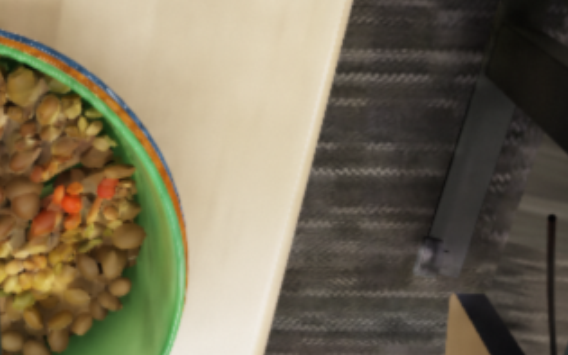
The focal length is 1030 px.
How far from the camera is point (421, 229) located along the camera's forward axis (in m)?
1.383

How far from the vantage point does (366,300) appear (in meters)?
1.408

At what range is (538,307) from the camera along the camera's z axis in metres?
1.430

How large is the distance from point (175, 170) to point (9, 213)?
0.178 ft

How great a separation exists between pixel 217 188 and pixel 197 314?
0.140 feet

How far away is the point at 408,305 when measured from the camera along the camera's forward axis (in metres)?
1.415

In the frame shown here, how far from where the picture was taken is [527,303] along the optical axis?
1.427 m

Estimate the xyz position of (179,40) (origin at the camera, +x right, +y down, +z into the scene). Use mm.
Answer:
(-30, -39, 296)

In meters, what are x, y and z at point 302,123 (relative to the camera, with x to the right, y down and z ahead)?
(0.005, -0.016, 0.306)

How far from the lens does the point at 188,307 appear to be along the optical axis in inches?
12.70

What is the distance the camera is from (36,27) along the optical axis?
0.292 metres

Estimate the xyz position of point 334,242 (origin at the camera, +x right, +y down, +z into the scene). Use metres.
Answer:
(0.067, 0.087, 1.380)

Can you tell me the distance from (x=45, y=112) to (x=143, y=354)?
0.223 feet

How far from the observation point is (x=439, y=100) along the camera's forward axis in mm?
1333

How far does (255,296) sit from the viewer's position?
32.3 cm
